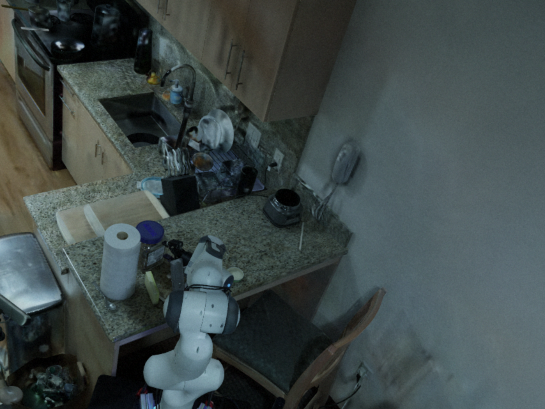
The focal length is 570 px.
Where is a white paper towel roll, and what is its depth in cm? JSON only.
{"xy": [119, 236], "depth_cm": 208.7}
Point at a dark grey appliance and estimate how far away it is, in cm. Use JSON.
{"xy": [275, 207], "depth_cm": 269.2}
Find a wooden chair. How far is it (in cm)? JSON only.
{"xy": [261, 353], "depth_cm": 256.0}
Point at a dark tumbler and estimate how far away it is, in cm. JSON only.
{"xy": [245, 186], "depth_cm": 284.3}
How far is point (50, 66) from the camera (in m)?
3.618
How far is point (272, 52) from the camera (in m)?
2.334
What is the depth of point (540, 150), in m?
1.853
